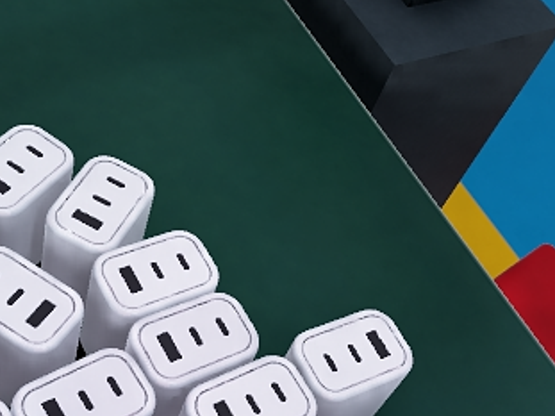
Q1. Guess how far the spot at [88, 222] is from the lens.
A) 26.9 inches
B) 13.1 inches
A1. B

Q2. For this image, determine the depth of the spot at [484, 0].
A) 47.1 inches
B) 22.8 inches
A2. B

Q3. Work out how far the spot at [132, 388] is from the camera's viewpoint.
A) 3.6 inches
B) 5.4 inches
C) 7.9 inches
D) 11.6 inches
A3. D

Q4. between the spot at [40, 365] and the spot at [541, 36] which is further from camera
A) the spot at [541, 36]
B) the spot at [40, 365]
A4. A

